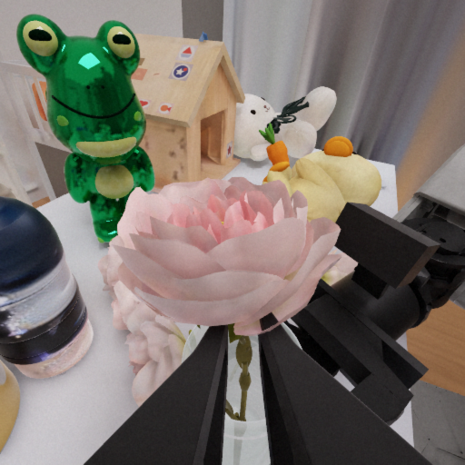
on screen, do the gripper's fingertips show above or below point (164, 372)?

In the shot, the gripper's fingertips are above point (164, 372).

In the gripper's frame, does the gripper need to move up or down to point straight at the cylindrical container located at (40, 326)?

Move down.

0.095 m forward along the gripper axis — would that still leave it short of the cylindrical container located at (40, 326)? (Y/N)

N.

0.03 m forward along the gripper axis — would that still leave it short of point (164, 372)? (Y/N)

Y.

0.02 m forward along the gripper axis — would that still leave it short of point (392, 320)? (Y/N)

Y.

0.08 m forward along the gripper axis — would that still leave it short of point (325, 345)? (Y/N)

N.

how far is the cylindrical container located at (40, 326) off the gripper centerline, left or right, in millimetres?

Should be 157 mm to the left.

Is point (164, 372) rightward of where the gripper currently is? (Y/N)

N.

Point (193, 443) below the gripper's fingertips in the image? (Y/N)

Y.

